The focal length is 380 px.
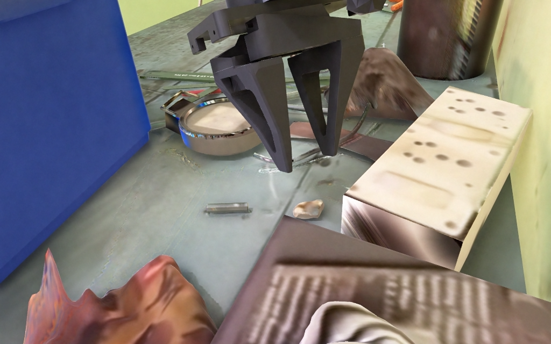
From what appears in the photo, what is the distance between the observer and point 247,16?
0.658 ft

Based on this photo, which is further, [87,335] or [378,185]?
[378,185]

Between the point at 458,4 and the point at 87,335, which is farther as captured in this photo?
the point at 458,4

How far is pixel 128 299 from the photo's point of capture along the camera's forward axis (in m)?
0.225

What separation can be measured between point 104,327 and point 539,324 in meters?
0.209

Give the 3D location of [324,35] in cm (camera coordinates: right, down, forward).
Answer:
(2.9, -7.9, 22.3)

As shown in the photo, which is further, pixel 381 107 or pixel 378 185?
pixel 381 107

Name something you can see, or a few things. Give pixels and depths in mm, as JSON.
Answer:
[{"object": "white socket box", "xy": [460, 168], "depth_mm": 252}, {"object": "round dark-rimmed disc", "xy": [214, 123], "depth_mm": 383}, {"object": "short metallic cylinder", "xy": [209, 208], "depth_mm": 305}, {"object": "long green strip", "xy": [206, 85], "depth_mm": 508}]

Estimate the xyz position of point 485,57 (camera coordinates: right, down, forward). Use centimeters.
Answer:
(27.7, -15.1, 50.6)

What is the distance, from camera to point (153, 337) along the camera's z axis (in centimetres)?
19.7

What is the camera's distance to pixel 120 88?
0.350 m

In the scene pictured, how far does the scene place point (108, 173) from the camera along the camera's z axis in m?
0.351

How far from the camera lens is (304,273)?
19.1 centimetres

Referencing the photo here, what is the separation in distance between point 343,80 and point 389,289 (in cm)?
12.7

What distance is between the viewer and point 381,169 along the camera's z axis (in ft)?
0.840

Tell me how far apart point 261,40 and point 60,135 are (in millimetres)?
180

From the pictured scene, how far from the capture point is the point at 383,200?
22.9 centimetres

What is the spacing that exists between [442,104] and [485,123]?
0.043 meters
